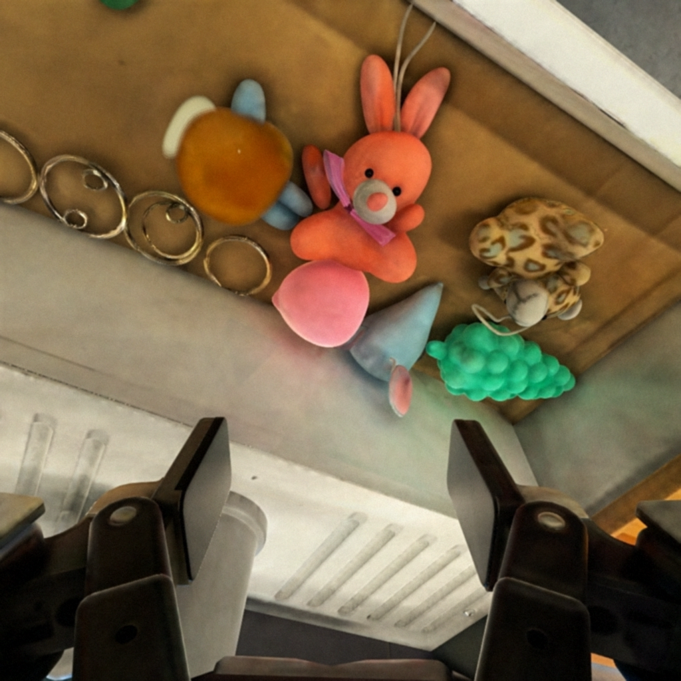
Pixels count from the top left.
> Robot, how far are your fingertips from the leopard print plush toy @ (531, 261)? A rough figure will do.
12 centimeters
> Give the horizontal offset in the image from the fingertips to the orange toy @ (213, 164). A rough figure will do.
left by 5 centimeters
> How much do the fingers need to go left or right to get in line with the metal rings @ (197, 248)? A rough figure will do.
left by 7 centimeters
> What's the fingertip-to-target distance if the target is the green bumpy toy @ (501, 372)? A rough figure will do.
14 centimeters
> Should the TCP slide left or right to align with the light blue plush toy @ (383, 352)?
right
> How should I move, left or right, to get my gripper in line with the surface at (201, 284)?
left
> Going 13 centimeters along the direction the fingers point: short of the salmon pink plush toy @ (391, 184) still?
no
